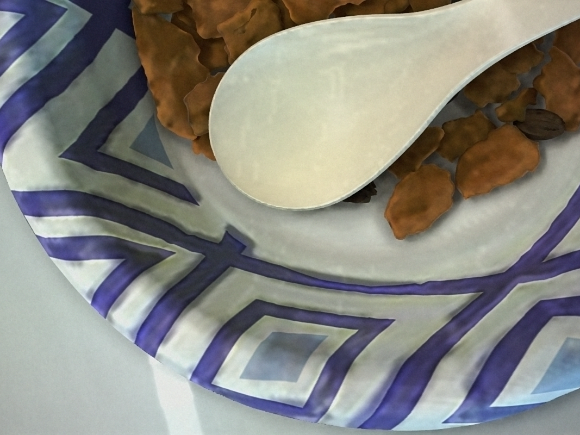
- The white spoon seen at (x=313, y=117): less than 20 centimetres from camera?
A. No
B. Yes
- B
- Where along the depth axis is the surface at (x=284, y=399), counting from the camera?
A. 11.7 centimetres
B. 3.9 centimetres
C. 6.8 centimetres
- A
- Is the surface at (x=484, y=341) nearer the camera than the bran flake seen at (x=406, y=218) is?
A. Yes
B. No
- A
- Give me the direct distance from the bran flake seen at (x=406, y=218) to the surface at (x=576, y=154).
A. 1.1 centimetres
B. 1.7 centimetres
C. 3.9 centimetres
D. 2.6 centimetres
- C
